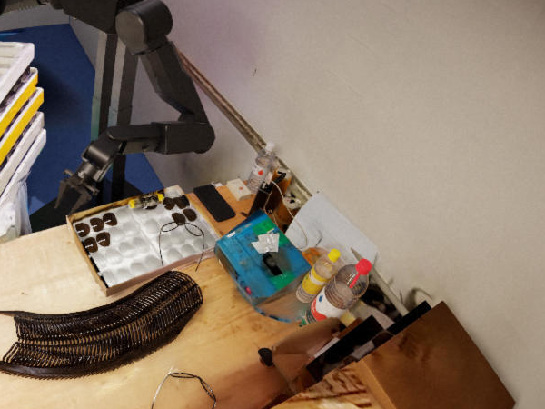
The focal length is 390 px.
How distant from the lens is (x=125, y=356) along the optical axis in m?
0.876

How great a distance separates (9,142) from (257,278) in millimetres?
866

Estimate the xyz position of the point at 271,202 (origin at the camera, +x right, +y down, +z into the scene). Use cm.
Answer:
(-0.5, -0.8, 142.4)

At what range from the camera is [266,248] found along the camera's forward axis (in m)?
1.176

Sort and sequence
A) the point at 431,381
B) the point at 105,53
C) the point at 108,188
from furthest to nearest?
the point at 108,188
the point at 105,53
the point at 431,381

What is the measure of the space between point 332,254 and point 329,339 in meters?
0.238

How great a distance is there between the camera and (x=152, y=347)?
0.927 metres

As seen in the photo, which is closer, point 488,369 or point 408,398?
point 408,398

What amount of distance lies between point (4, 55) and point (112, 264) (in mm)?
815

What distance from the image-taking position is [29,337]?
79.8cm

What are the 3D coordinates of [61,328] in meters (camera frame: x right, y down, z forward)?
(-0.525, 0.308, 0.844)

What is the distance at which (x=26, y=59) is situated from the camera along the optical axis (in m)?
1.025

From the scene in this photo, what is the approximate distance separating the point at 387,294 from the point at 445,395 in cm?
44.6

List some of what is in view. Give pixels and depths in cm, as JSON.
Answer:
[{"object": "carton", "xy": [427, 345], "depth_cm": 84.2}, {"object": "large water bottle", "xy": [335, 296], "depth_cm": 104.6}, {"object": "blue box", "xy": [250, 264], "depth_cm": 114.0}, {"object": "brown cardboard tray box", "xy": [73, 218], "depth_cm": 110.7}]

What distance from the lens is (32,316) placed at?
83.9 cm

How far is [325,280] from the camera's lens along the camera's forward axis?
3.740 feet

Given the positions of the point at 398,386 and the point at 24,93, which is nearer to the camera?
the point at 398,386

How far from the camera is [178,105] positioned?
3.534ft
